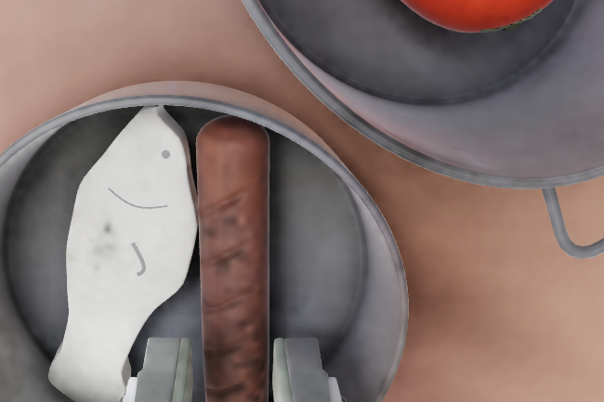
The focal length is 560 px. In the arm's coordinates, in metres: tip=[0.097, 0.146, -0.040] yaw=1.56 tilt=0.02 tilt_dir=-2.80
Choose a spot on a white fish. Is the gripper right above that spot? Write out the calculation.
White fish: at (114, 259)
Where the gripper would land: (233, 326)
Gap right in the picture ≈ -0.032 m
Gap up in the picture ≈ 0.030 m
Picture right, in the arm's axes = (cos(yaw), sin(yaw)) = (cos(1.56), sin(1.56)) = (0.011, 1.000)
Picture up, in the arm's axes = (-sin(yaw), cos(yaw)) = (-1.000, 0.011)
Move = gap right · picture right + gap up · picture up = -0.032 · (0.011, 1.000) + 0.030 · (-1.000, 0.011) = (-0.030, -0.032) m
Goal = tip + move = (0.097, 0.146) + (-0.030, -0.032) = (0.067, 0.114) m
Distance to move = √((-0.030)² + (-0.032)²) = 0.044 m
Lined up (within 0.02 m)? 0.044 ≥ 0.02, so no
